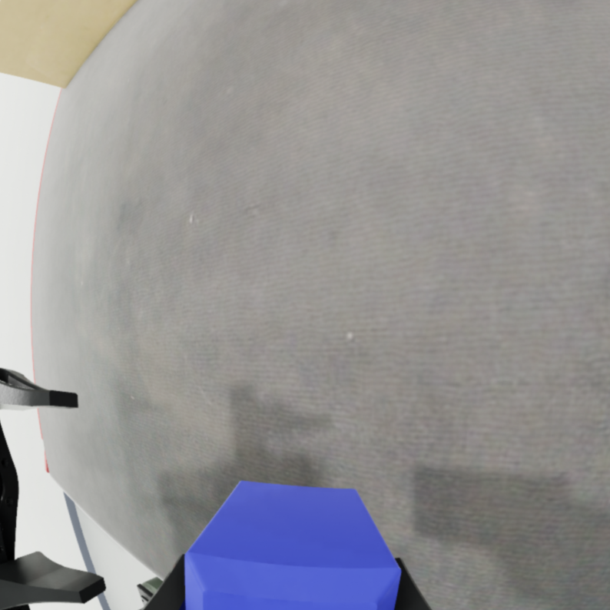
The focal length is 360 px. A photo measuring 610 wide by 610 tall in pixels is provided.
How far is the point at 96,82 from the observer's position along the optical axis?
54.0cm

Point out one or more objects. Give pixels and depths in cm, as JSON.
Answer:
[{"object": "brown cardboard box", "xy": [28, 41], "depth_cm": 49.0}]

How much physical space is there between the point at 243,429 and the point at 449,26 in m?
0.33

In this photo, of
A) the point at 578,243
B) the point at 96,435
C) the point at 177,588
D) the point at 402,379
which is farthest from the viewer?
the point at 96,435

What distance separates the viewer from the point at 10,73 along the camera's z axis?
568 millimetres

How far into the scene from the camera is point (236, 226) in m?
0.28

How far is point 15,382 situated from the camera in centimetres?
15.2

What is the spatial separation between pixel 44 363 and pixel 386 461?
2.461 ft

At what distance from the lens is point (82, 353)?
1.537 ft

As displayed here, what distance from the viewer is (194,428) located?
301 millimetres

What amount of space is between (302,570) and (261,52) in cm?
35.6

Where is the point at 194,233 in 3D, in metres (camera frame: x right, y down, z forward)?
(-0.098, -0.065, 0.305)

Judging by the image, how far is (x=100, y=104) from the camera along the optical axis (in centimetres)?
50.1

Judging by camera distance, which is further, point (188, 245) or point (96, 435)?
point (96, 435)

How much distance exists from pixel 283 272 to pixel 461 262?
11.9cm

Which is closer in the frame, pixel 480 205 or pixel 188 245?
pixel 480 205

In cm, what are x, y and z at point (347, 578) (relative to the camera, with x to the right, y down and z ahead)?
(0.9, 5.4, 5.6)

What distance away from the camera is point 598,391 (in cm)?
13.2
